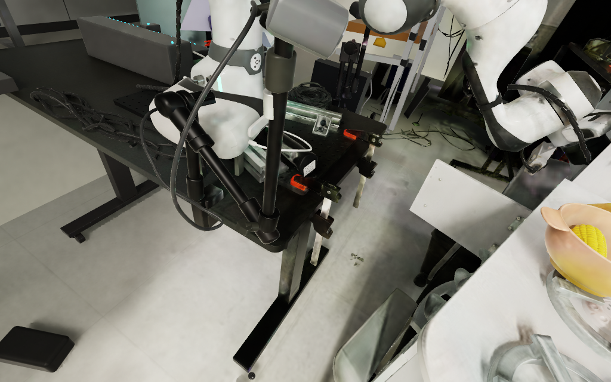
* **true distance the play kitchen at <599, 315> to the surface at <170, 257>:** 136.1 centimeters
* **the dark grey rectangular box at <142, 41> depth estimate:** 83.9 centimeters
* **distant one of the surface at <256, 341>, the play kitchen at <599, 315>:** the surface at <256, 341>
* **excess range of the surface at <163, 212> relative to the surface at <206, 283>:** 25.7 centimeters
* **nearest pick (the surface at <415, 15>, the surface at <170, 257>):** the surface at <415, 15>
